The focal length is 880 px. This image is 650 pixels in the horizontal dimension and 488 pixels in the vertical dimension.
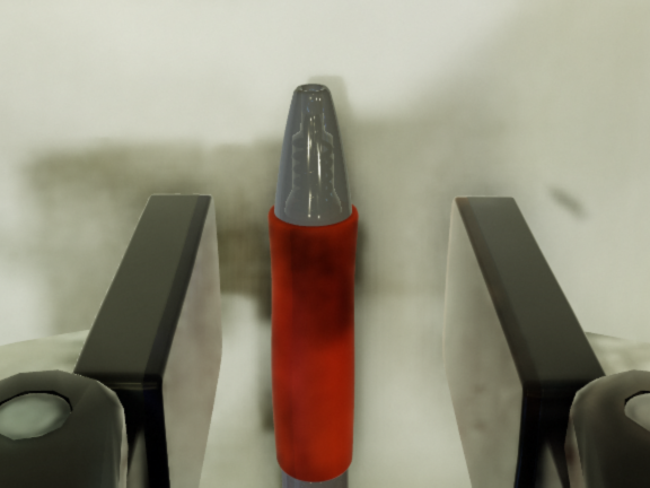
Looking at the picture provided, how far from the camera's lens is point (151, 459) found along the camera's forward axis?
68 millimetres

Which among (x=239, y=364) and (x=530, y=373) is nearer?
(x=530, y=373)

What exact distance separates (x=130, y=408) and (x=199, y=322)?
0.021 meters

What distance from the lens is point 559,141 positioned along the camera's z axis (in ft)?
0.377

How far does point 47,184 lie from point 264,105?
3.0 cm

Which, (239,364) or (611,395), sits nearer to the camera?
(611,395)

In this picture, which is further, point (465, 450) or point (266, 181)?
point (266, 181)

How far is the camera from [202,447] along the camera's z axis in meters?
0.088

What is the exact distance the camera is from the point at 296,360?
0.376 feet

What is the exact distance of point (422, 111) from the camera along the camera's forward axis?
113 millimetres

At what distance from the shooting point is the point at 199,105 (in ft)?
0.365

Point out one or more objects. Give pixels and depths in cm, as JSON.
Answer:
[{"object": "red grey pen", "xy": [306, 453], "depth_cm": 12.0}]

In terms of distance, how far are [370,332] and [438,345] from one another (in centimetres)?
1.0

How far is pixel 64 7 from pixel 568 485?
0.261 ft

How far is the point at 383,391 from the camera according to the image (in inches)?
5.13

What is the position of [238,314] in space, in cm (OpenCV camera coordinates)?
(-1.2, 1.0, 12.4)

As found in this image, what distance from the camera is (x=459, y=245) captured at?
9.3 centimetres

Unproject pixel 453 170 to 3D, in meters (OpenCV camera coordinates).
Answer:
(0.017, -0.010, 0.116)
